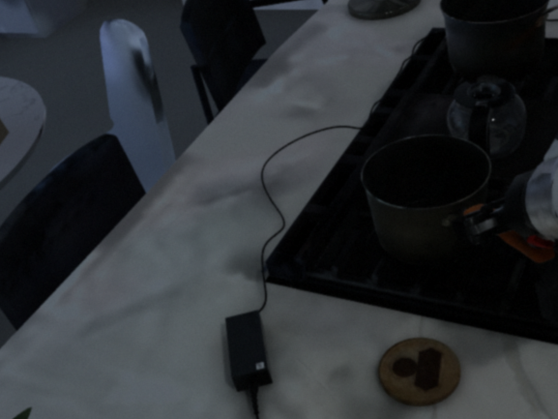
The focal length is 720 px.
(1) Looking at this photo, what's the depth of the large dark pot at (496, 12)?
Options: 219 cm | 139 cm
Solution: 139 cm
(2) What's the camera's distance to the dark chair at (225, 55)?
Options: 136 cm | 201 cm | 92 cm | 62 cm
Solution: 201 cm
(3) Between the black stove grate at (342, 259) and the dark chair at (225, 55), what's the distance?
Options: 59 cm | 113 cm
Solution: 113 cm
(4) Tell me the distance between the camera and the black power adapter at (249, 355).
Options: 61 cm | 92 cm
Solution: 92 cm
